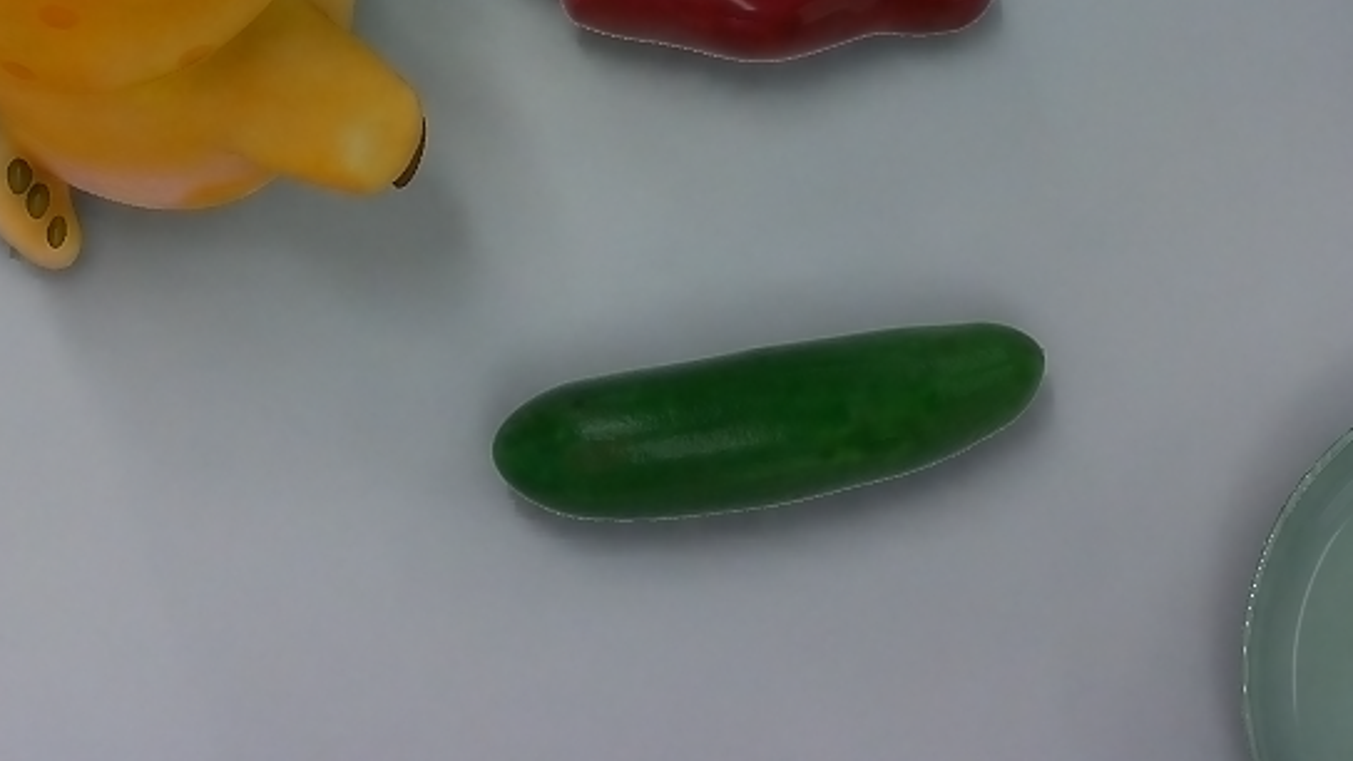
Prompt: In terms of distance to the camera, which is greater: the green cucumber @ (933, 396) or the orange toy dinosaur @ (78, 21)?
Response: The green cucumber

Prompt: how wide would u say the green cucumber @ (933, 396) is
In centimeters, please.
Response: ~4.7 cm

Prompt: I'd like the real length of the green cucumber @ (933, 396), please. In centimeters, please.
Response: ~16.5 cm

